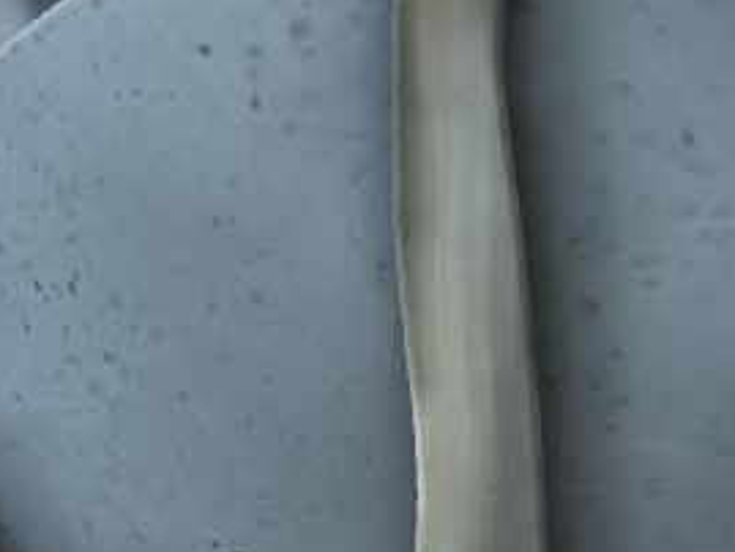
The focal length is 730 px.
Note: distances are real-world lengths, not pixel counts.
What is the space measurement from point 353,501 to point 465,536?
0.95 inches

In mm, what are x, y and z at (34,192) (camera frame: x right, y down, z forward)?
(-72, -17, 146)

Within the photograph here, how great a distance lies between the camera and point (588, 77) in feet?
0.398

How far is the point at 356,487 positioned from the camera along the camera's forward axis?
0.469ft

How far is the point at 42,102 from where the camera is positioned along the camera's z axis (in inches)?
5.58

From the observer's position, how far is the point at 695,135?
11.9 centimetres

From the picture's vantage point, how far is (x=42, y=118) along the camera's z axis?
142 mm

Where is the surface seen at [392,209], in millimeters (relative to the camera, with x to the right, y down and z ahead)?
(4, -12, 132)

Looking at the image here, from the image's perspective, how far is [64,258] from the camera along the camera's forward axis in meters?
0.147

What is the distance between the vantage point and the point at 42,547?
6.40 inches

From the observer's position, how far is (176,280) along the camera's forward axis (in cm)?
14.2

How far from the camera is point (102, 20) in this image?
136 mm

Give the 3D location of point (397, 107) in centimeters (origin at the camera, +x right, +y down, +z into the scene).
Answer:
(0.5, -2.8, 12.2)

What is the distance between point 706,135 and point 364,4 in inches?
2.62

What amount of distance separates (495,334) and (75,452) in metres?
0.098

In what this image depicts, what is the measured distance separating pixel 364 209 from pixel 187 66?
0.044m

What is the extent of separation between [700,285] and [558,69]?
0.156 feet

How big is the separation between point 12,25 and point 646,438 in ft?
0.944
